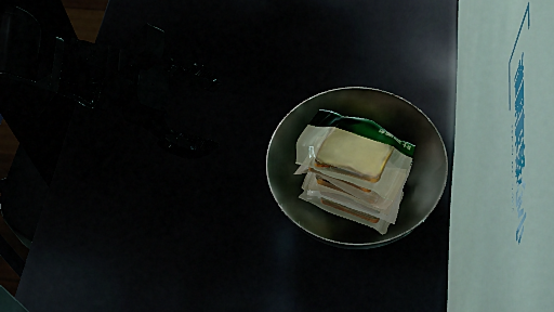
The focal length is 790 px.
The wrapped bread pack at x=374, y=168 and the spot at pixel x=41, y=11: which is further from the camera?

spot at pixel x=41, y=11

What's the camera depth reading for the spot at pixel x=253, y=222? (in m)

1.36

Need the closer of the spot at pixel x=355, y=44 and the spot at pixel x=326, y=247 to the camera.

spot at pixel x=326, y=247

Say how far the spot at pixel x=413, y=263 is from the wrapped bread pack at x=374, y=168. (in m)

0.21

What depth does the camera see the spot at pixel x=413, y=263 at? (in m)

1.31

